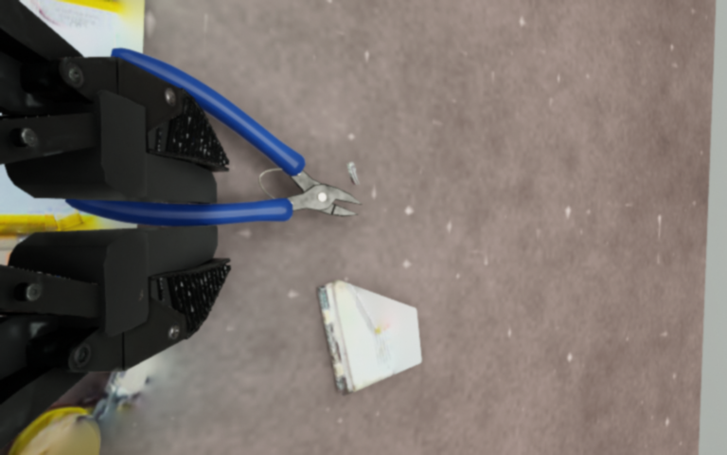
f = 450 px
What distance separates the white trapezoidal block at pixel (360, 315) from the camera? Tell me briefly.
The depth is 25.1 cm.
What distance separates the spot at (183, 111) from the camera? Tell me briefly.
The depth is 15.3 cm.
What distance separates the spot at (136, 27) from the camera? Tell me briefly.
The depth is 19.6 cm.
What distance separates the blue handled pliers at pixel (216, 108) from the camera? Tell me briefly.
The depth is 19.1 cm.
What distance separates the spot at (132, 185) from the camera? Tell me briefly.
The depth is 12.3 cm.
